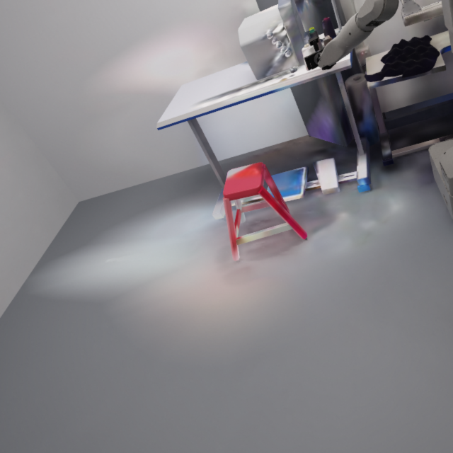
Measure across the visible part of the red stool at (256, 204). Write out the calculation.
Actual size ≈ 44.3 cm
Edges: (244, 166), (266, 236)
Size in pixels = √((266 - 244)² + (236 - 166)²) = 73 px
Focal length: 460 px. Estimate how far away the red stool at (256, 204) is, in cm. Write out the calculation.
Depth = focal length × actual size / size in pixels = 460 × 44.3 / 73 = 279.2 cm
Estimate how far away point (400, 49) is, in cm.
287.5
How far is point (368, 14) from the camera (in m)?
1.790
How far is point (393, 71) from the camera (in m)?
2.703
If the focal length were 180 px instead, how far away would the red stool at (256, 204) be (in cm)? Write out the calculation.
Depth = focal length × actual size / size in pixels = 180 × 44.3 / 73 = 109.2 cm
